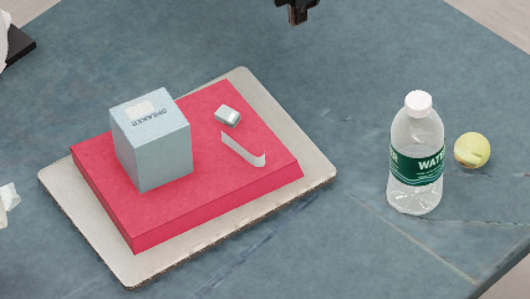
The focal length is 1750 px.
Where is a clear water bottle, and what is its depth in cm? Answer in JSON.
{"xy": [423, 181], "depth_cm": 203.9}
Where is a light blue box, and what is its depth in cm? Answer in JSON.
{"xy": [153, 133], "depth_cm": 200.7}
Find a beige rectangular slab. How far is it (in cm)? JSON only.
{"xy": [88, 208], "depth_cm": 208.0}
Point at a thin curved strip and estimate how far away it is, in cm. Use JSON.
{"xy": [232, 143], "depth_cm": 209.9}
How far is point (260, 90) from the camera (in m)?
2.20
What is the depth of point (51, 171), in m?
2.12
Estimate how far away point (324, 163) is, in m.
2.12
